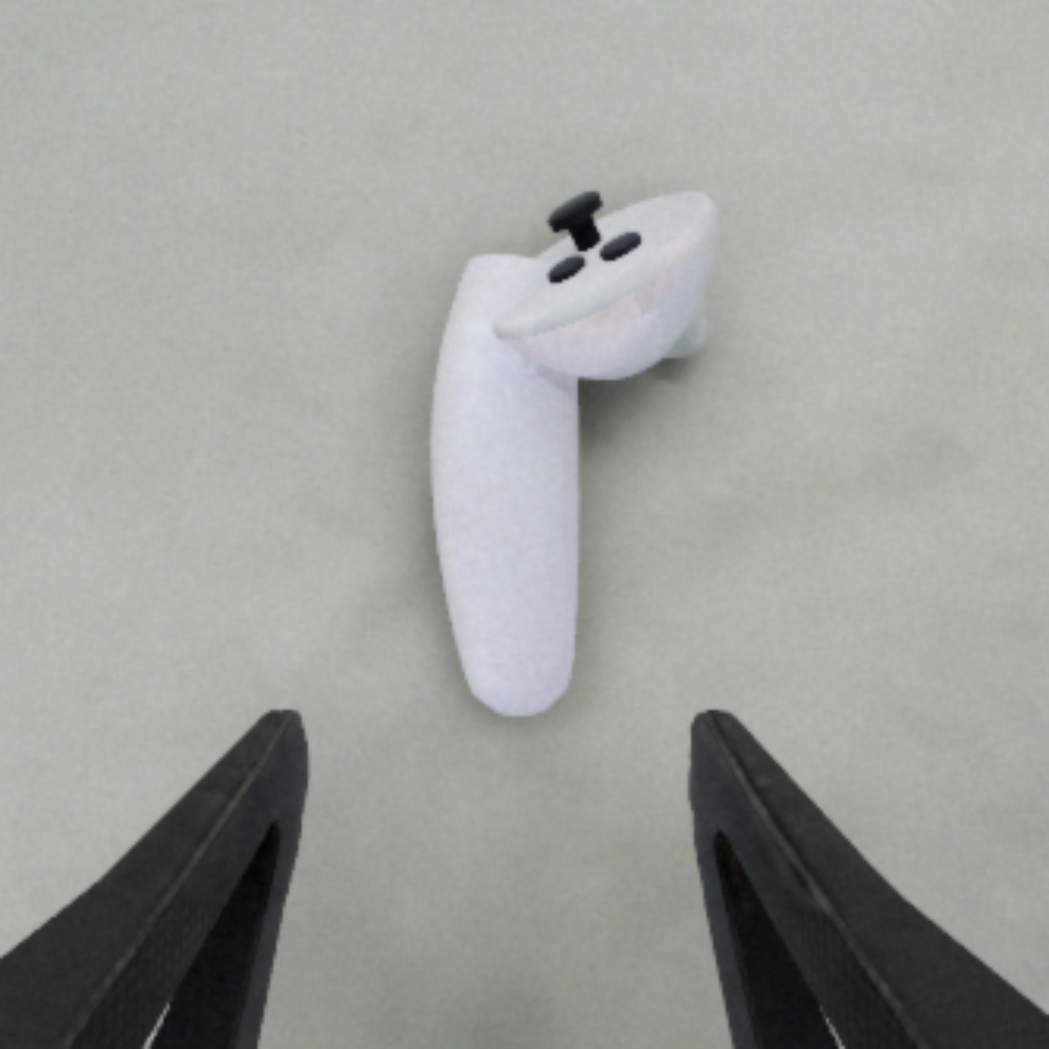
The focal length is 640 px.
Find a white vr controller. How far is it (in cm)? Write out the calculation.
Pixel: (504, 434)
Edges: (453, 631), (626, 207)
Apparent size = sqrt((626 - 453)**2 + (631 - 207)**2) = 458 px
Actual size ~ 10.7 cm
Depth = focal length * actual size / apparent size = 640 * 10.7 / 458 = 15.0 cm
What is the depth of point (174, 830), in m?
0.071
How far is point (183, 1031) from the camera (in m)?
0.076
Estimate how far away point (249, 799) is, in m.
0.078
